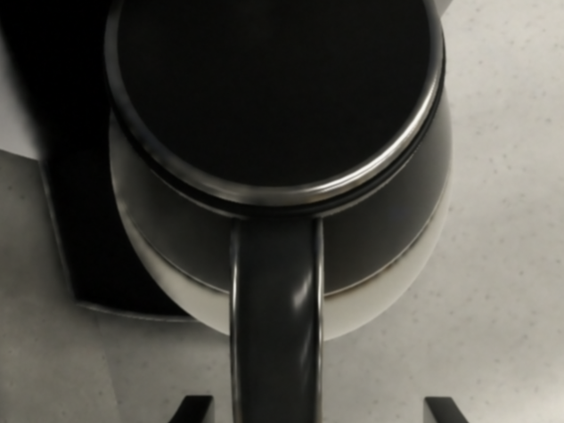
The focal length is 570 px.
What distance separates the spot at 325,209 from the camera? Roughly is fine.
=> 13 cm
Who is nearer to the camera, the spot at 353,214 or the spot at 148,406?
=> the spot at 353,214
Tell me how far into the scene the spot at 207,115 sits, measured from the camera. Roughly is fine.
=> 13 cm
From the viewpoint of this shot, is the spot at 537,279 under 25 cm away? Reply YES or NO.
=> NO
From this vantage point, how far off is the spot at 330,179? Roughly is fine.
=> 13 cm
How much distance lies between the spot at 325,209 and the spot at 148,406, point to point? Roughly is fine.
=> 23 cm
